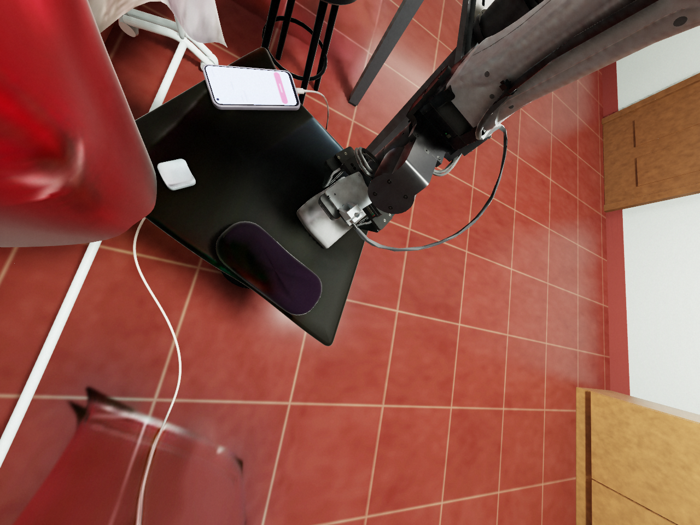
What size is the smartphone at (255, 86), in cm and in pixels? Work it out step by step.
Actual size: about 16.2 cm
Endpoints: (207, 86), (295, 87)
Size in pixels = sqrt((295 - 207)^2 + (87 - 86)^2) = 88 px
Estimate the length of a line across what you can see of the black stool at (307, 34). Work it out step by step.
Actual size: about 21.5 cm
Endpoints: (267, 18), (329, 44)
Size in pixels = sqrt((329 - 267)^2 + (44 - 18)^2) = 67 px
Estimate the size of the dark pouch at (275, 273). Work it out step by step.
Actual size: about 19.2 cm
Endpoints: (225, 230), (313, 306)
Size in pixels = sqrt((313 - 225)^2 + (306 - 230)^2) = 116 px
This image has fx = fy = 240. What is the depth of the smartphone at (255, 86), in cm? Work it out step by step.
Depth = focal length * actual size / size in pixels = 240 * 16.2 / 88 = 44.2 cm
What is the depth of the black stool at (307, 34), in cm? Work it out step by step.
Depth = focal length * actual size / size in pixels = 240 * 21.5 / 67 = 77.0 cm
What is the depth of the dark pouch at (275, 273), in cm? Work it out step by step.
Depth = focal length * actual size / size in pixels = 240 * 19.2 / 116 = 39.7 cm
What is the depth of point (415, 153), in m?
0.252
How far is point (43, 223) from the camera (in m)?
0.215
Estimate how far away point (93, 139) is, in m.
0.200
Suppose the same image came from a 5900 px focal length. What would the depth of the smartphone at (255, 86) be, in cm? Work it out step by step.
Depth = focal length * actual size / size in pixels = 5900 * 16.2 / 88 = 1086.1 cm
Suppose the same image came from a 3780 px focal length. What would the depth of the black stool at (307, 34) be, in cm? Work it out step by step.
Depth = focal length * actual size / size in pixels = 3780 * 21.5 / 67 = 1213.0 cm
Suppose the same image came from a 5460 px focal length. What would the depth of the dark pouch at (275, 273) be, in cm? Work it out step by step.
Depth = focal length * actual size / size in pixels = 5460 * 19.2 / 116 = 903.7 cm
